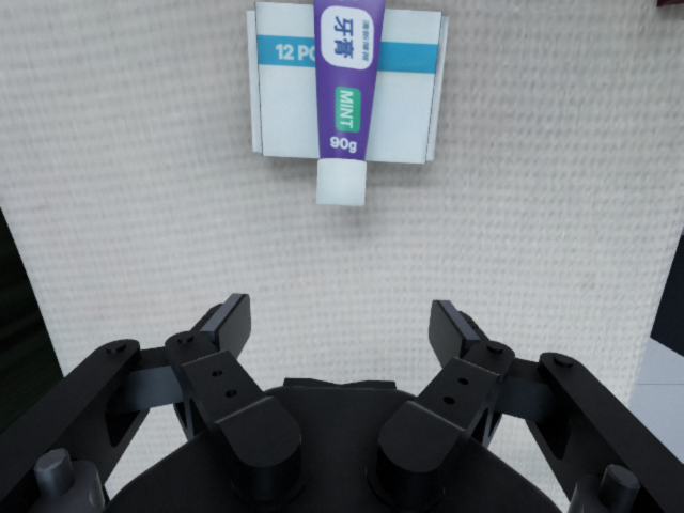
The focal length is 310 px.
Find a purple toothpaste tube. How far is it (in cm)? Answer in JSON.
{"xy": [358, 34], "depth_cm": 19.5}
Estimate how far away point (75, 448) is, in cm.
6.9
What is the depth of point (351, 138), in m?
0.20
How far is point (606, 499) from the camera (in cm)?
6.2
